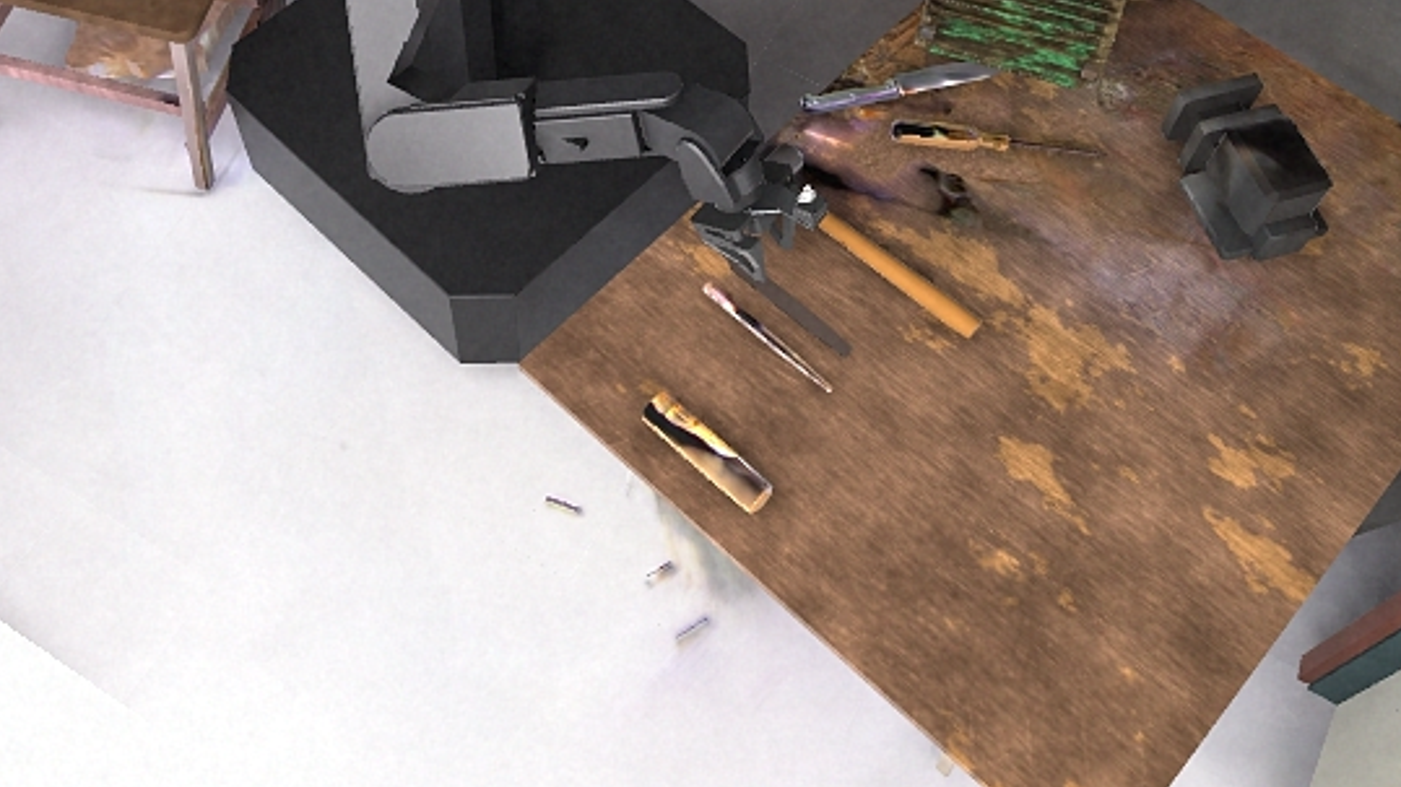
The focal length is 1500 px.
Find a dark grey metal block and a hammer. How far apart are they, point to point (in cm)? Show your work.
Dark grey metal block: pixel (1243, 209), depth ≈ 162.3 cm
Hammer: pixel (874, 255), depth ≈ 162.1 cm
Difference in the image plane ≈ 40.2 cm
Depth difference = 162.3 - 162.1 = 0.2 cm
Straight-line distance = sqrt(difference in the image plane^2 + depth difference^2) = sqrt(40.2^2 + 0.2^2) = 40.2 cm
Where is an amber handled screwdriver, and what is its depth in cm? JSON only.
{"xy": [947, 133], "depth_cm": 170.9}
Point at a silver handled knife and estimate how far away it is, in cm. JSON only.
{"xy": [929, 81], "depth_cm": 177.1}
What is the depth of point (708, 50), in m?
2.253
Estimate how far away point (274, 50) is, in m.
2.236
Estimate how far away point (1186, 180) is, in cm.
168.5
